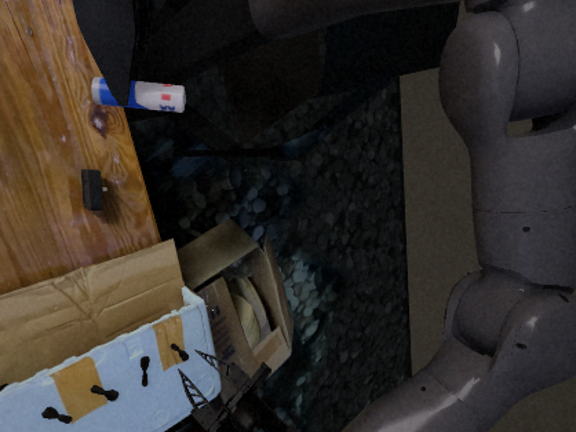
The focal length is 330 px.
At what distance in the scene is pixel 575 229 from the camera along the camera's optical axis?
381mm

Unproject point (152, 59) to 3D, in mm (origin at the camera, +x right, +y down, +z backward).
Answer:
(-394, -444, -897)

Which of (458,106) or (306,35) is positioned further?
(306,35)

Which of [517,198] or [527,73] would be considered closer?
[527,73]

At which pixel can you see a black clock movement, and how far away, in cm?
(88, 200), 42.3 cm

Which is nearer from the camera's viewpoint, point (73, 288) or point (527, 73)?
point (527, 73)

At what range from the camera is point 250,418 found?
37.7 centimetres

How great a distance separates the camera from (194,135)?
130.4 centimetres

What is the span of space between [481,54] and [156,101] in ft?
1.021

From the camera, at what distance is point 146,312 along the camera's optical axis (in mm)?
546

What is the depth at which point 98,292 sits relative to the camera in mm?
485

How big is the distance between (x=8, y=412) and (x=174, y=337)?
226 millimetres

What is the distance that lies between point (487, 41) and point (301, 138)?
0.638 meters

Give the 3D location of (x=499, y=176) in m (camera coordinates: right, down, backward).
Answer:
(0.212, -0.040, -0.383)

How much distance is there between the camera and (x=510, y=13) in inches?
13.59

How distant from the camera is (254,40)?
64.0 centimetres

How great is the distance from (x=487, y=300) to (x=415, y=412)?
0.495ft

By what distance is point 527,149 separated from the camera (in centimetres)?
36.6
